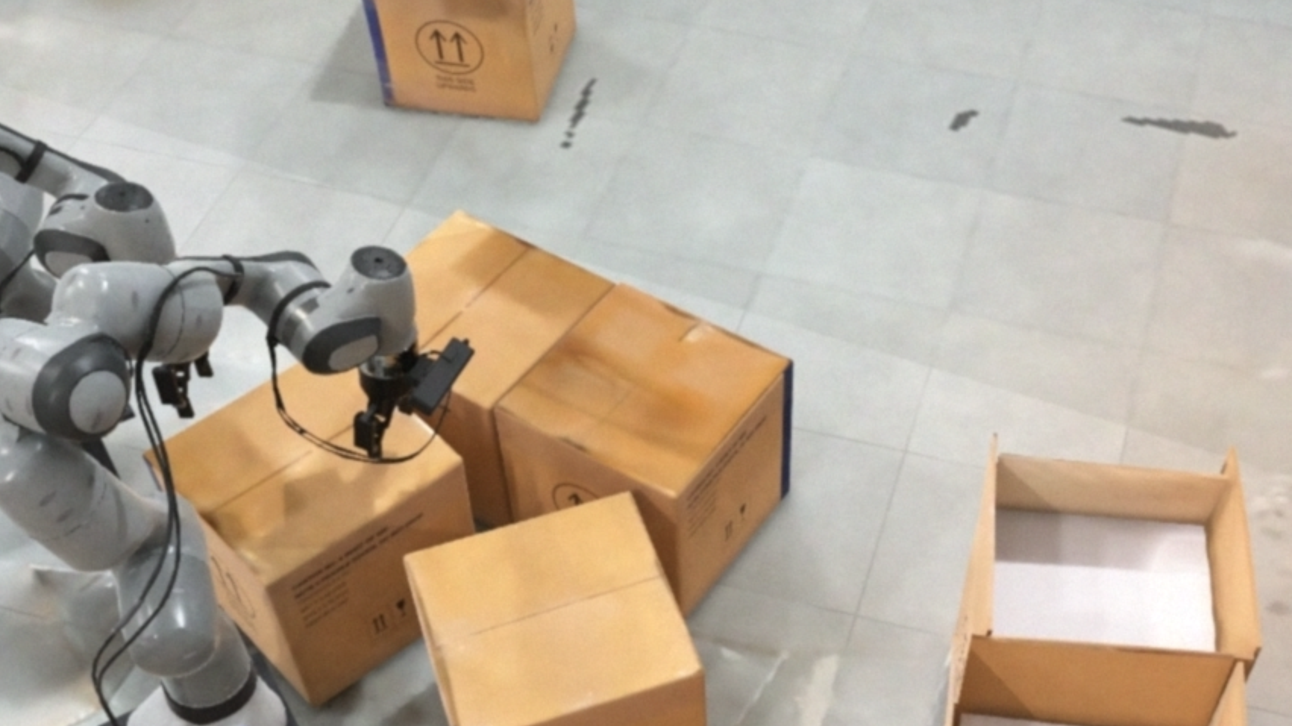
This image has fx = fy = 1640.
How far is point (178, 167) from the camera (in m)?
3.288
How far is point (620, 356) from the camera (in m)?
2.525
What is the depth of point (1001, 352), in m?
2.981
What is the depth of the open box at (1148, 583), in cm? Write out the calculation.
True size ≈ 40.9 cm
Edges: (965, 575), (1255, 589)
Size in the image = √((1255 − 965)² + (589 − 575)²) = 290 px
Distance = focal length × true size / size in the image = 1640 × 40.9 / 290 = 231.3 cm
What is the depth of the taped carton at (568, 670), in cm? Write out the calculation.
True size ≈ 33.7 cm
Edges: (444, 708), (689, 634)
Size in the image = √((689 − 444)² + (708 − 634)²) = 256 px
Distance = focal length × true size / size in the image = 1640 × 33.7 / 256 = 215.9 cm
